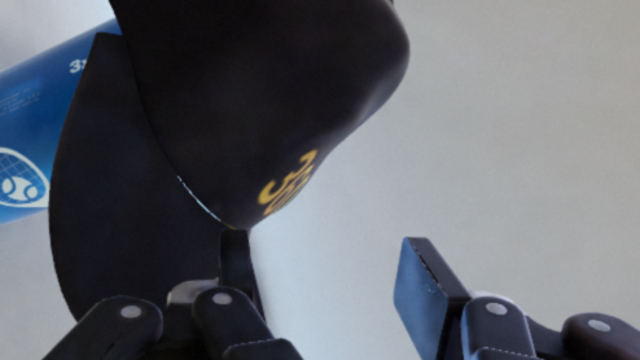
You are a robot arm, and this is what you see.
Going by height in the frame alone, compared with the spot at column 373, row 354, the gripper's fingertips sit higher.
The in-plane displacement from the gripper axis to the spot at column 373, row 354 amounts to 10.3 cm right and 23.3 cm down.
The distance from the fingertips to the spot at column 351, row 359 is 38.5 cm.
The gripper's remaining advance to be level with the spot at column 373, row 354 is 28.3 cm.
